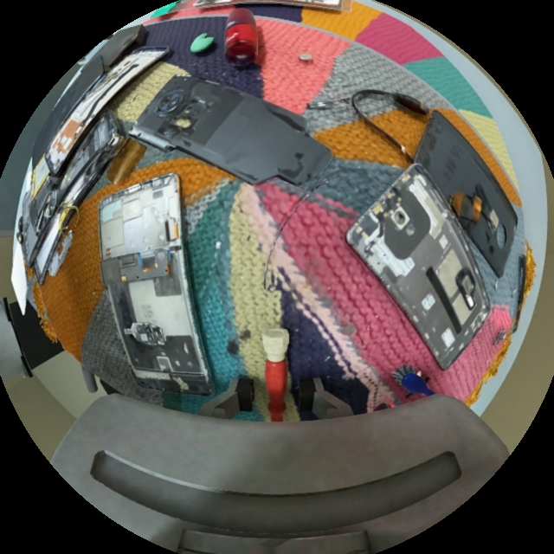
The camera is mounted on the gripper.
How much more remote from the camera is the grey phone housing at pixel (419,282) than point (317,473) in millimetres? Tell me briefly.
Around 64 mm, I think.
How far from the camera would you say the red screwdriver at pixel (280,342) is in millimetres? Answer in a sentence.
It's roughly 106 mm from the lens.
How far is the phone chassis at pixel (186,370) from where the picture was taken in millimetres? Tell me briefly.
122 mm.
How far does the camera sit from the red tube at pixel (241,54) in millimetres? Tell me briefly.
Estimated at 77 mm.
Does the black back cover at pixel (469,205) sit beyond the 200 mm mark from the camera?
no
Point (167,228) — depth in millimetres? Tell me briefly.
Close to 107 mm.
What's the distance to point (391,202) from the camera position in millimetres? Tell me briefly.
102 mm.
